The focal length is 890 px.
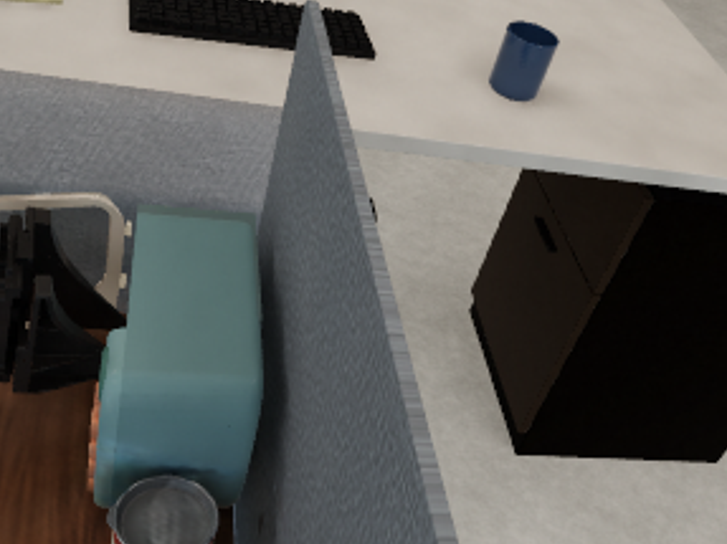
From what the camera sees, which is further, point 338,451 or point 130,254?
point 130,254

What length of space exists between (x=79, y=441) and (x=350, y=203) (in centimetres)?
34.2

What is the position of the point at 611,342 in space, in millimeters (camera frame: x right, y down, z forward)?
(443, 127, 1597)

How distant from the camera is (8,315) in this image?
607 millimetres

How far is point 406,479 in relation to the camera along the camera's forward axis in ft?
1.20

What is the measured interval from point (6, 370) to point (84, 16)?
2.472 ft

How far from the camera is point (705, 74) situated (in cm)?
161.6

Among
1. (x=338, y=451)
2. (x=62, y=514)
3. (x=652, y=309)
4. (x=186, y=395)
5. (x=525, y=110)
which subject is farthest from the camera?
(x=652, y=309)

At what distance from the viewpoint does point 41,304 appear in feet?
2.02

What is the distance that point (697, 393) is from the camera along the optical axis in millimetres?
1732

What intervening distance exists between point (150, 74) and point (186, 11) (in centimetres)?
16.8

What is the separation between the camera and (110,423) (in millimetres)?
568

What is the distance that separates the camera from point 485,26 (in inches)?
60.90

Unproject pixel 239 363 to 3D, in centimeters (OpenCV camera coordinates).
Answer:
(-8.3, 6.1, 59.4)

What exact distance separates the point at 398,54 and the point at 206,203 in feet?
2.03

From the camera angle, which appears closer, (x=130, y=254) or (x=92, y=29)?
(x=130, y=254)

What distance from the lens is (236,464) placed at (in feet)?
2.02
